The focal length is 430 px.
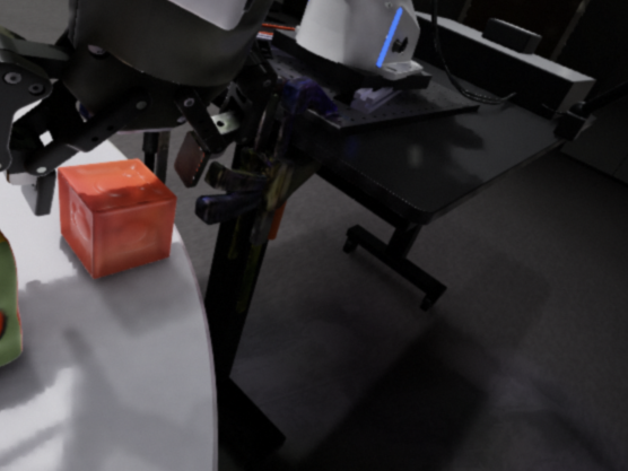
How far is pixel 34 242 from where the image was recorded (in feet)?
0.95

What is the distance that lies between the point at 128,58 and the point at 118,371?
159mm

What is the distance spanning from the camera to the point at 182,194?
1690mm

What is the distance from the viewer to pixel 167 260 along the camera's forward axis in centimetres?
31.0

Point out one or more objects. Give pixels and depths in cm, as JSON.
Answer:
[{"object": "small red-orange cube toy", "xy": [129, 226], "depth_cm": 27.3}]

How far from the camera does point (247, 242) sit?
2.271ft

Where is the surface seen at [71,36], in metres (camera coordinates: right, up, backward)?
(-0.098, 0.080, -0.175)

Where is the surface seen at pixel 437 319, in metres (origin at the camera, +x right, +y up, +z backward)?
(0.438, -0.296, -1.494)

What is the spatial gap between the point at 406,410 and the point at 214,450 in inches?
41.44

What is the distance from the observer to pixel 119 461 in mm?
196

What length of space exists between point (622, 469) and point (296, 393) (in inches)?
37.63

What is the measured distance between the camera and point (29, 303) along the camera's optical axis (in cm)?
25.0

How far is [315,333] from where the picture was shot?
128.8 cm

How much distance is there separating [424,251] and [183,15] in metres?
1.77

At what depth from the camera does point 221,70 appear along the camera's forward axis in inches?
7.22

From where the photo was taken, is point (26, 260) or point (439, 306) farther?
point (439, 306)

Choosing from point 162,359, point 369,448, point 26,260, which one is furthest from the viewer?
point 369,448

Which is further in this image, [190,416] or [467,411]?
[467,411]
